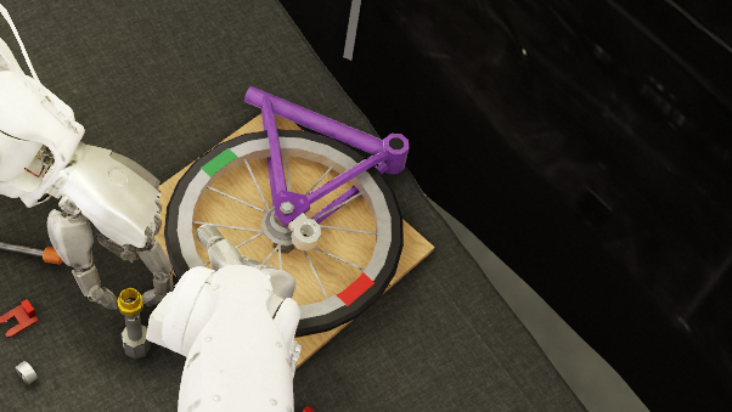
- Find the distance between the surface at column 5, row 78 and the camera. [feet]
- Relative to the camera, the surface at column 5, row 78 sits at a depth of 3.6 ft.
- If you stretched a string from the surface at column 5, row 78 straight to the surface at column 440, row 252, how long would it be in feet?
- The 3D distance between the surface at column 5, row 78 and the surface at column 440, row 252 comes to 1.8 ft.
- Under 2 ft from the camera, the surface at column 440, row 252? True or false?
- False.
- Tell me how far into the scene the surface at column 150, row 311 sits, measured from the camera. [feet]
- Measured from the camera, the surface at column 150, row 311 is 4.3 ft away.
